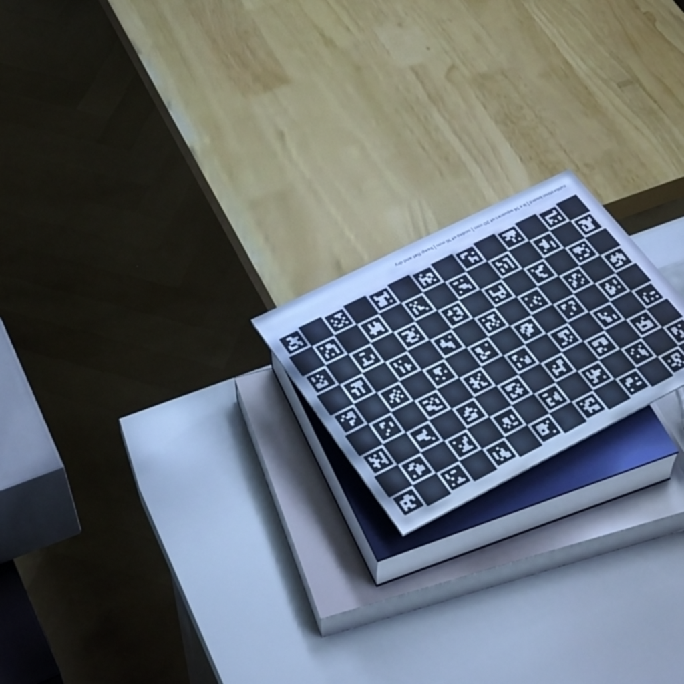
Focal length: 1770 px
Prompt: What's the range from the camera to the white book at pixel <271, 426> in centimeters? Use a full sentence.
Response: Looking through the camera, the white book at pixel <271, 426> is about 137cm away.

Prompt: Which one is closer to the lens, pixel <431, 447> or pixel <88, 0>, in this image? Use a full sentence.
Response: Weighing pixel <431, 447> against pixel <88, 0> for camera distance, the nearer is pixel <431, 447>.

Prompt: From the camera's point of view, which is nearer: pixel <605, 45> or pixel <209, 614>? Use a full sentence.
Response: Between pixel <605, 45> and pixel <209, 614>, the one closer to the camera is pixel <209, 614>.

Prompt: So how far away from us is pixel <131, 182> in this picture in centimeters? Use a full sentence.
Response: The camera sees pixel <131, 182> at a depth of 253cm.

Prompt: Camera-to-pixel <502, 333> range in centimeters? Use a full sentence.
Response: From the lens, pixel <502, 333> is about 134cm away.

